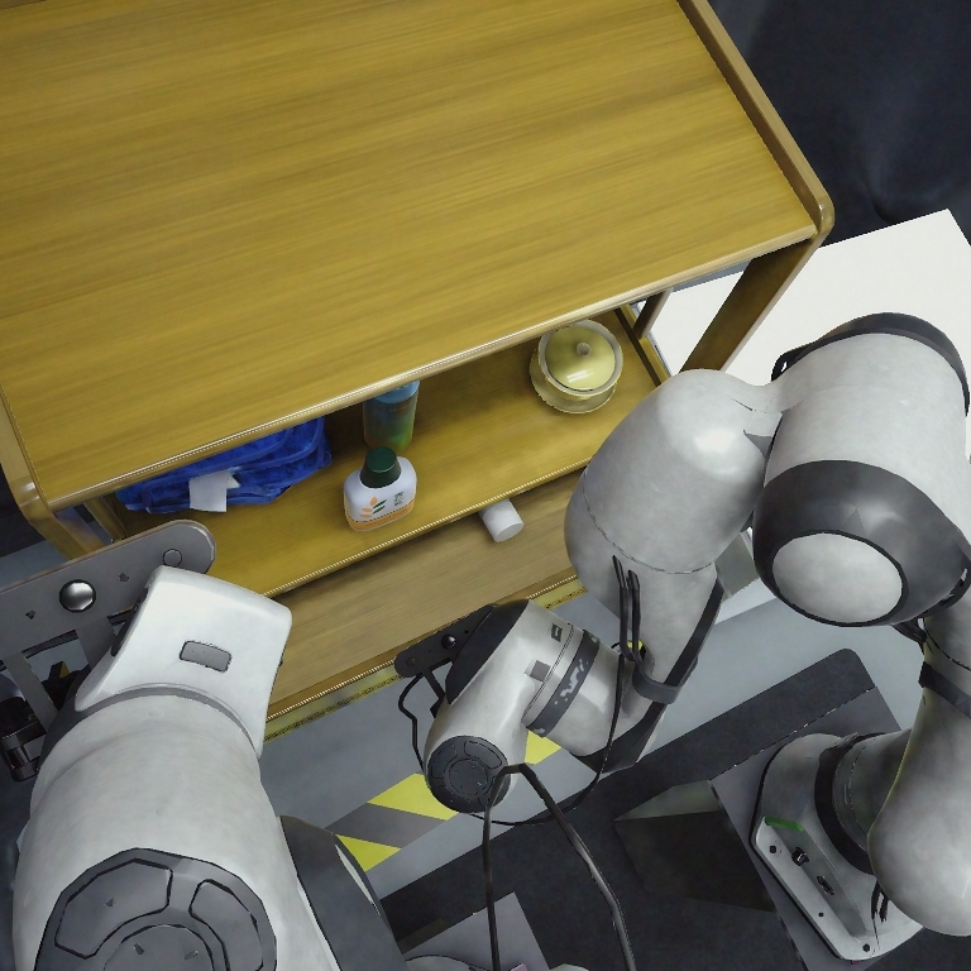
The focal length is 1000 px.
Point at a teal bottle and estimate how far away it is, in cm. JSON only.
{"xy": [400, 421], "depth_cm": 103.5}
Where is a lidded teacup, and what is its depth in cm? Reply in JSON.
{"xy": [610, 336], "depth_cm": 114.9}
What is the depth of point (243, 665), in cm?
44.3
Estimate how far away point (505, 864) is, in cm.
172.7
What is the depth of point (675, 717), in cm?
188.1
